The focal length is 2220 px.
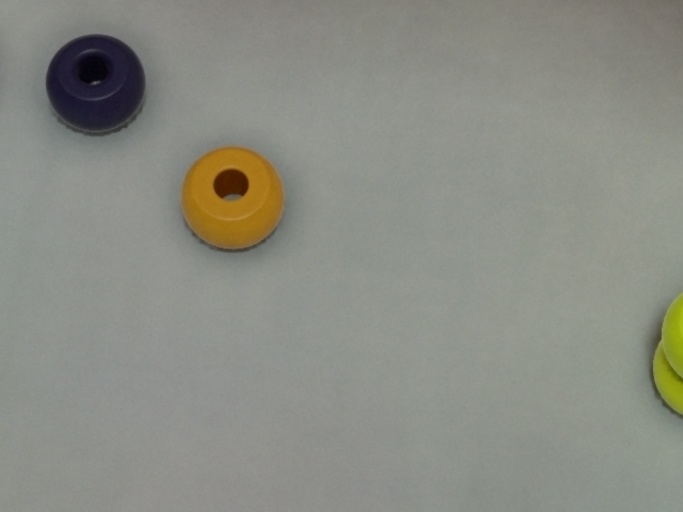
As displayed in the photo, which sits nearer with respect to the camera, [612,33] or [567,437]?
[567,437]

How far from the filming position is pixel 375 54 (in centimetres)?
70.6

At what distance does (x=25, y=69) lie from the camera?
70.5 cm

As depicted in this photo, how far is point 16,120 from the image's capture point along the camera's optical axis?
69.8 centimetres

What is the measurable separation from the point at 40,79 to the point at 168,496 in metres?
0.145

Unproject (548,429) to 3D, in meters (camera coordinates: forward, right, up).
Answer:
(0.656, 0.061, -0.051)

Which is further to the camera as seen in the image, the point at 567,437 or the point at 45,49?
the point at 45,49

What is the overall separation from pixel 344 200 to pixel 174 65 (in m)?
0.072

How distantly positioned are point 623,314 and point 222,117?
140 mm

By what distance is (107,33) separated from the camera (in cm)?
71.0

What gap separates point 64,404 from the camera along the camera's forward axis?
66.0 centimetres

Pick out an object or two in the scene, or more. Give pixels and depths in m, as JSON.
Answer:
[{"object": "purple bead", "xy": [120, 62], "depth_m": 0.684}, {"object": "yellow-orange bead", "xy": [209, 172], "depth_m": 0.669}]

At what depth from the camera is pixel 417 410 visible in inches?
25.93

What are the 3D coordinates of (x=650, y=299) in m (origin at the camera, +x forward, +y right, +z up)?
(0.672, 0.094, -0.013)

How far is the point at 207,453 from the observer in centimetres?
65.4

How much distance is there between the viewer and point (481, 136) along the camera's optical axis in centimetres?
69.5

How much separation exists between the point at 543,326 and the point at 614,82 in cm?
8.7

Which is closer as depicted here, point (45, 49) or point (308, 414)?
point (308, 414)
